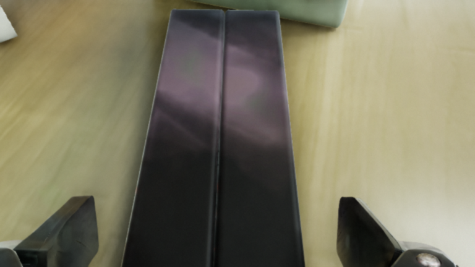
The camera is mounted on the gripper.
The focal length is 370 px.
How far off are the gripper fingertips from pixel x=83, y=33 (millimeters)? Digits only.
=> 156
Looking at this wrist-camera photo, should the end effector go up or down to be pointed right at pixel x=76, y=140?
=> up
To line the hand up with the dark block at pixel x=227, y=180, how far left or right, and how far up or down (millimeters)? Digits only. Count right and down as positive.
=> 3, -8
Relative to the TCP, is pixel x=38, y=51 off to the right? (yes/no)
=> No
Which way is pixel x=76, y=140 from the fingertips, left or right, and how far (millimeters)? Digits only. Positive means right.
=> -72
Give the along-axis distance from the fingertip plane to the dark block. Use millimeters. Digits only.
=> 7
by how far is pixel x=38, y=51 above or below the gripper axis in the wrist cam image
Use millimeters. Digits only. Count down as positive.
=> -56
